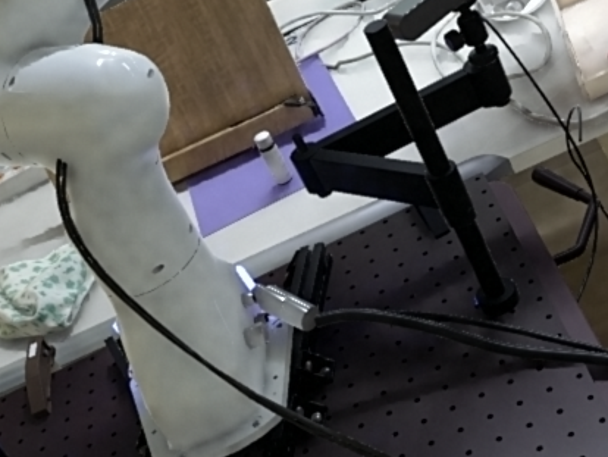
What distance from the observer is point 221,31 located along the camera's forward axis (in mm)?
1697

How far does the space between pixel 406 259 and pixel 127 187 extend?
382mm

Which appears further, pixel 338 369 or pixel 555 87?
pixel 555 87

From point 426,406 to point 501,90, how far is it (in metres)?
0.339

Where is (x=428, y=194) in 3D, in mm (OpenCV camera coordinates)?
(120, -33, 1158)

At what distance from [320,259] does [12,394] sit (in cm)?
42.1

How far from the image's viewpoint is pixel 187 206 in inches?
67.14

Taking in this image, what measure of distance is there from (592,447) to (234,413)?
339mm

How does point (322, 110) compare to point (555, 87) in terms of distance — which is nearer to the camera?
point (555, 87)

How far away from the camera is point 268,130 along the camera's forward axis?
171.3 centimetres

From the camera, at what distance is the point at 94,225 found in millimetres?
1118

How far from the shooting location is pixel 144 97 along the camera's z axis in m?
1.025

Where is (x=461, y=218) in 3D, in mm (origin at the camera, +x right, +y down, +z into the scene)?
(151, -10, 1148)

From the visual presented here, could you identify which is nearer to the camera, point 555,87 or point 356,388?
point 356,388

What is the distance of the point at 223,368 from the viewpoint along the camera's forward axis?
1156 millimetres

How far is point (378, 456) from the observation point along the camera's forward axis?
1.067 metres

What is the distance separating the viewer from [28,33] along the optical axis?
1.098 meters

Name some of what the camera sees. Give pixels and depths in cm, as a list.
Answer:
- patterned cloth (44, 301): 158.2 cm
